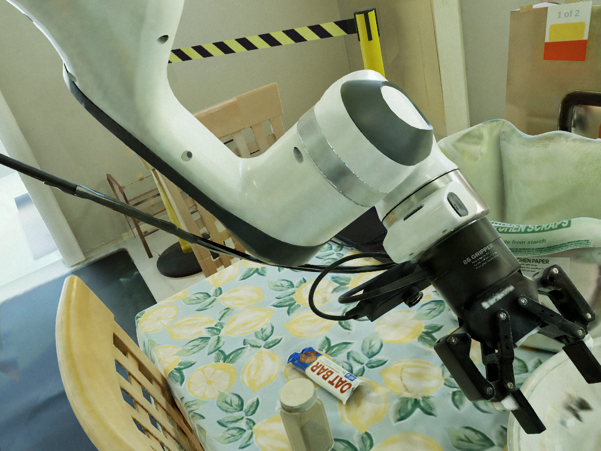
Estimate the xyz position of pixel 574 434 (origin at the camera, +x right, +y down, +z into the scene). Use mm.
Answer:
(302, 230, 597)

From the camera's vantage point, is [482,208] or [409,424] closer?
[482,208]

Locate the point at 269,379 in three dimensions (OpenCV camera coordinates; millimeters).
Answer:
(-46, 228, 804)

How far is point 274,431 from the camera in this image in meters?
0.720

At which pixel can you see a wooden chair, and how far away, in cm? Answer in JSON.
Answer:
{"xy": [86, 372], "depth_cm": 62.9}

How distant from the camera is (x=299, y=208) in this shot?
0.431 meters

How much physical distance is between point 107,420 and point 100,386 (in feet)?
0.353

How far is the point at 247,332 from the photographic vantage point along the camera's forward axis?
2.981ft

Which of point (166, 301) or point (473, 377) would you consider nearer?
point (473, 377)

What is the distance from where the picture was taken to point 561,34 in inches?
31.40

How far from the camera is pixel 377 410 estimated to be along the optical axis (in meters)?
0.709

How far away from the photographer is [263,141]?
150.8 centimetres

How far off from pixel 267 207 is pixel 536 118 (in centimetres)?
61.9

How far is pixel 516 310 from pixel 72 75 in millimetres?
399

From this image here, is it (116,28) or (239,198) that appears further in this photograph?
(239,198)

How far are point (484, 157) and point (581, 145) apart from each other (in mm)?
124

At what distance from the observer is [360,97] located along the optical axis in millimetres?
405

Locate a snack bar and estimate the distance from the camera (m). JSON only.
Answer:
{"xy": [331, 379], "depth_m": 0.757}

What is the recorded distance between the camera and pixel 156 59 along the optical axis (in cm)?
34.3
